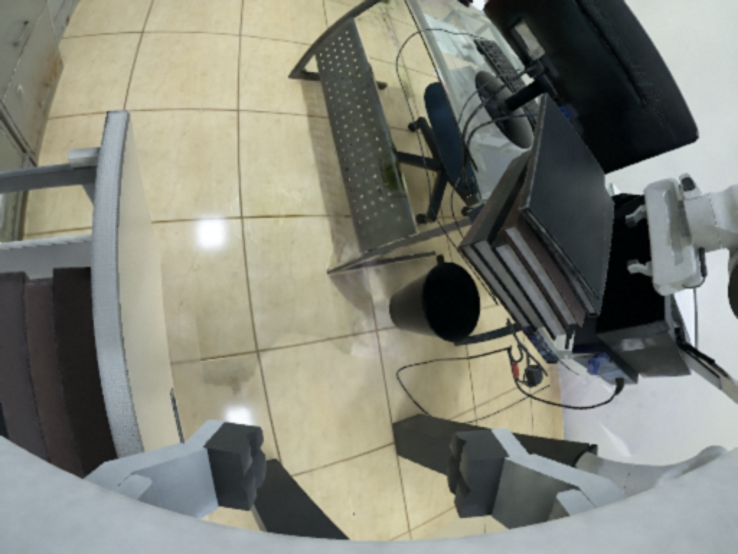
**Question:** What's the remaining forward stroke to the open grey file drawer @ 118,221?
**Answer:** 0.043 metres

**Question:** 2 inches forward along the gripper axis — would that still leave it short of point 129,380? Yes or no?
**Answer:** no

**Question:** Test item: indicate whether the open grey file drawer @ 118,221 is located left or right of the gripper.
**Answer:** left

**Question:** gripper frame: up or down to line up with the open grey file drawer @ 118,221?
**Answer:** up

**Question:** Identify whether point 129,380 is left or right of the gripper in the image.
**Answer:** left

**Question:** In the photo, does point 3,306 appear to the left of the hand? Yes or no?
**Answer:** yes

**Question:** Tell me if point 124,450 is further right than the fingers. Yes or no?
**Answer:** no

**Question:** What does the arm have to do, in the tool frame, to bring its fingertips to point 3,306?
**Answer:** 0.228 metres to the left, then 0.026 metres up, then 0.046 metres forward

